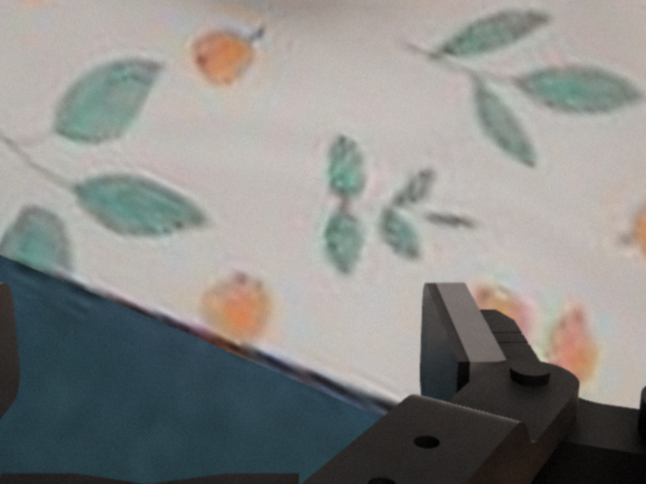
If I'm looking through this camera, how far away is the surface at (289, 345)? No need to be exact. 30 cm
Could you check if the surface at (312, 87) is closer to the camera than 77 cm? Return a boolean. true
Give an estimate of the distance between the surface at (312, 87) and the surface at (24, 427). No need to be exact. 16 cm
